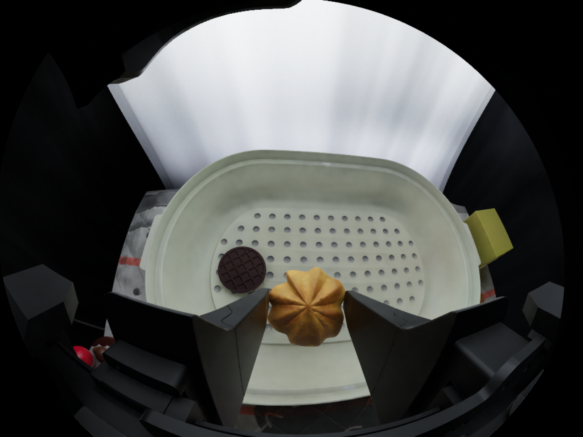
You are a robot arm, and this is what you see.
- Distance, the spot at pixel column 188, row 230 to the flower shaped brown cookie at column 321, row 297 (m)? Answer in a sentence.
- The flower shaped brown cookie at column 321, row 297 lies at a distance from the spot at pixel column 188, row 230 of about 0.145 metres.
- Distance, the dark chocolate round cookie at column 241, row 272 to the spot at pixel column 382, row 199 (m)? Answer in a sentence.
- The spot at pixel column 382, row 199 lies at a distance from the dark chocolate round cookie at column 241, row 272 of about 0.185 metres.
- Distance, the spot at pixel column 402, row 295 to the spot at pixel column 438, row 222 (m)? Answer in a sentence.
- The spot at pixel column 438, row 222 lies at a distance from the spot at pixel column 402, row 295 of about 0.096 metres.
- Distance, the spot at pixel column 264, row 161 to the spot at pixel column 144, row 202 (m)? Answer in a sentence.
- The spot at pixel column 144, row 202 lies at a distance from the spot at pixel column 264, row 161 of about 0.172 metres.
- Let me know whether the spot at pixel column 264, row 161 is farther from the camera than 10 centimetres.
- Yes.
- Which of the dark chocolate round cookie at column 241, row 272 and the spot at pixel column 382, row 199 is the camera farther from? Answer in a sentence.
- Depth comparison of the dark chocolate round cookie at column 241, row 272 and the spot at pixel column 382, row 199: the farther is the spot at pixel column 382, row 199.
